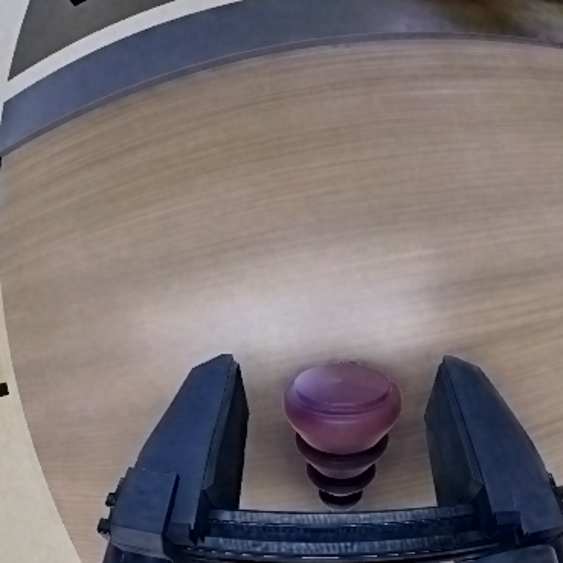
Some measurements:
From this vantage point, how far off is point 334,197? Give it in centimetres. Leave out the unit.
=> 12.3
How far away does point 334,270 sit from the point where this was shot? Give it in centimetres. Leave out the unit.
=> 12.1
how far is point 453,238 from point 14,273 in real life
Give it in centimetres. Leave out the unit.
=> 18.0
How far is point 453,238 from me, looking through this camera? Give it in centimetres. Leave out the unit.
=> 11.7
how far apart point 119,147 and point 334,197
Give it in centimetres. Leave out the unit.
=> 8.8
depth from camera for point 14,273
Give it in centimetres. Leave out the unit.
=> 13.8
